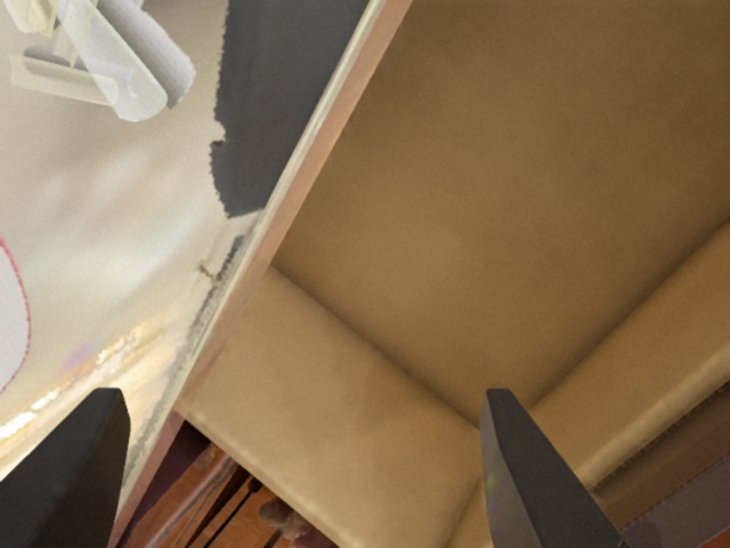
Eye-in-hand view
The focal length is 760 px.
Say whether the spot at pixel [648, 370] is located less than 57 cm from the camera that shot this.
Yes
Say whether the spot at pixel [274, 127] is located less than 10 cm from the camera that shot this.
No
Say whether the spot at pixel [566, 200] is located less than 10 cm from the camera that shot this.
No
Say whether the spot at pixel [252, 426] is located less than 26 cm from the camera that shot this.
No
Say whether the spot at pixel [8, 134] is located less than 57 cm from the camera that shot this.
Yes
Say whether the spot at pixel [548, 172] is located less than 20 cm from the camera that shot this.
No
